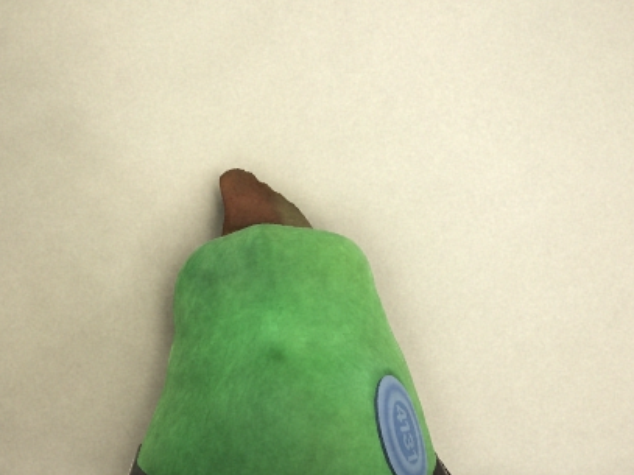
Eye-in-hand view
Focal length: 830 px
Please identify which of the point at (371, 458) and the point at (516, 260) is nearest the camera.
That would be the point at (371, 458).
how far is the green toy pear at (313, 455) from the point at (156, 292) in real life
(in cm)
Around 7.1cm, point to point.
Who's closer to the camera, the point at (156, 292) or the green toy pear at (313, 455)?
Looks like the green toy pear at (313, 455).
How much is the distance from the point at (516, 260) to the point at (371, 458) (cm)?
Roughly 7.7cm.
